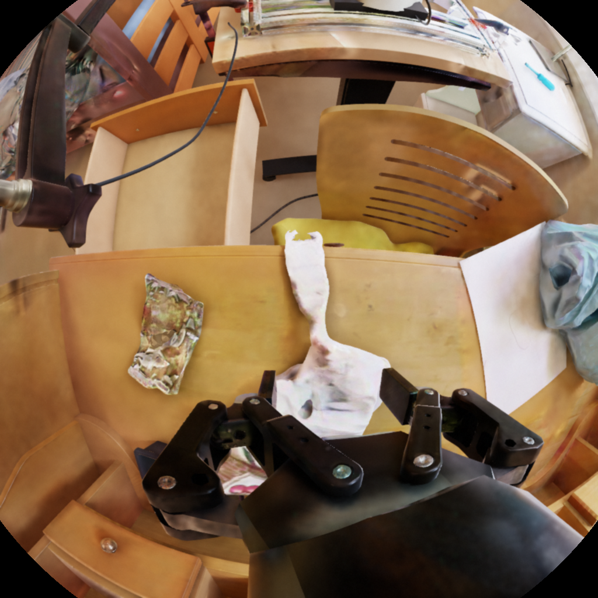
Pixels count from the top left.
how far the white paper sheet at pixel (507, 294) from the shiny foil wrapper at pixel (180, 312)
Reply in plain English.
approx 43.5 cm
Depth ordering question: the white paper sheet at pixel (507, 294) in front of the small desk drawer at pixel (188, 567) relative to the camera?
no
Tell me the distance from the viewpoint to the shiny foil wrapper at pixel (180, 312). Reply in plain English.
Maybe 28.3 cm.
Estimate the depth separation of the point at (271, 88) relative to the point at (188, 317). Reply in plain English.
68.3 cm behind.
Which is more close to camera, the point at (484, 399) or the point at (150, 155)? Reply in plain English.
Closer: the point at (484, 399)
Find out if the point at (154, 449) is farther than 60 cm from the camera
no
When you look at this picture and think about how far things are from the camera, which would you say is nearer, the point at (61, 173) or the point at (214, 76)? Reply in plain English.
The point at (61, 173) is closest.
